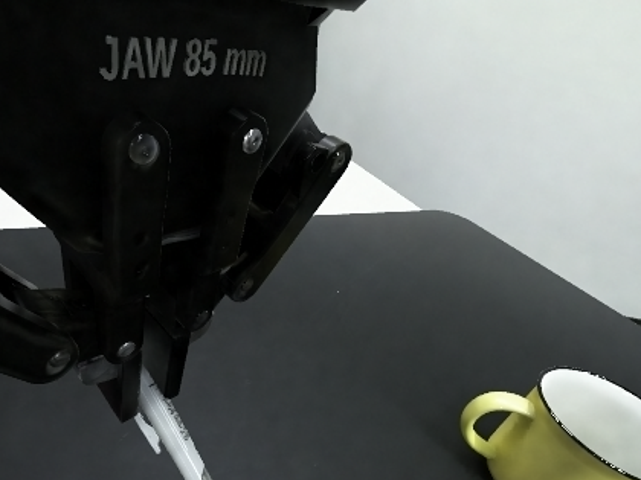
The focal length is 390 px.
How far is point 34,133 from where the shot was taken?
5.7cm

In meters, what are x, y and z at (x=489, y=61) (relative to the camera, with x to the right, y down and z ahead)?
(0.489, -0.533, 1.510)

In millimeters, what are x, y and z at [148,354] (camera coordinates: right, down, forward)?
(-63, 42, 127)

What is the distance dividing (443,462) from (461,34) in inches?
60.10

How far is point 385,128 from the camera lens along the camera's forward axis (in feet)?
5.91

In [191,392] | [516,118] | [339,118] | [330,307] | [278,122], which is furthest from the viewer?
[339,118]

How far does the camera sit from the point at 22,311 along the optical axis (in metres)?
0.07

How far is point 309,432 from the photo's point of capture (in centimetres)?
30.4

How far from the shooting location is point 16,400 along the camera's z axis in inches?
9.51

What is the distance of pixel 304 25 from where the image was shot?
9.3 cm

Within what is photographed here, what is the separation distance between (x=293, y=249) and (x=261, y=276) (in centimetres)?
43.3

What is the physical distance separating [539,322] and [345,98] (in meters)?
1.54

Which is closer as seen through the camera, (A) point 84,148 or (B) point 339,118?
(A) point 84,148

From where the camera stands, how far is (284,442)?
288mm

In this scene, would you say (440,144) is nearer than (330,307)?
No

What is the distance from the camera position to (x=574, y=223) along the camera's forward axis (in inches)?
54.41

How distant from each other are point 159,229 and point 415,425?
1.103 feet

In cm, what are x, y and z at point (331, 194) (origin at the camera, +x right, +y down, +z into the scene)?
(0.4, -8.0, 85.4)

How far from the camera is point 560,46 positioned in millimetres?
1379

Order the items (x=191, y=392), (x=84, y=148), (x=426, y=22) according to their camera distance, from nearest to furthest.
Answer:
(x=84, y=148), (x=191, y=392), (x=426, y=22)

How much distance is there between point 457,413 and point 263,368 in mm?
184

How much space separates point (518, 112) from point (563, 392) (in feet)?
4.21
